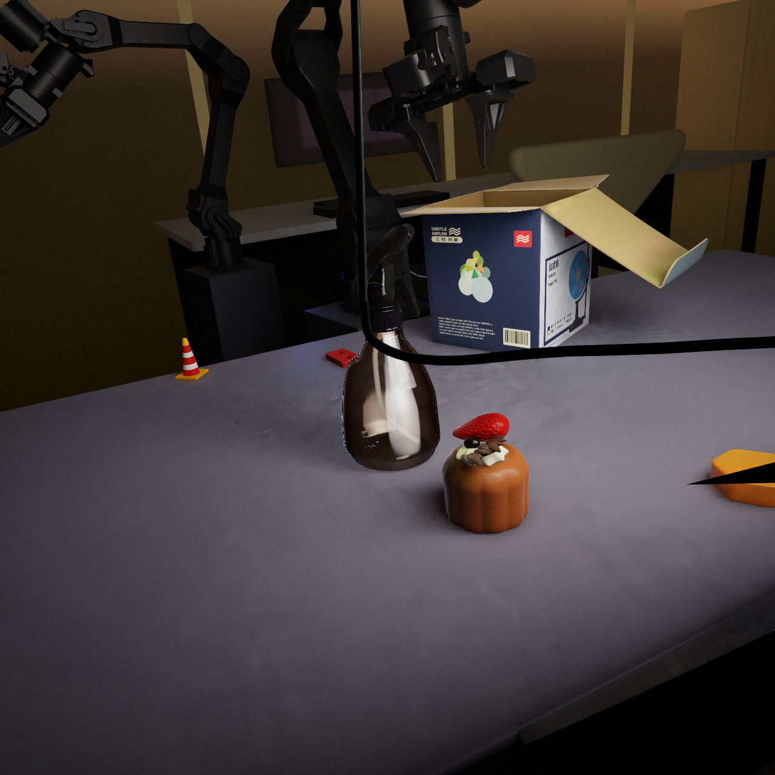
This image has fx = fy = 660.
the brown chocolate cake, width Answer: Roughly 55 millimeters
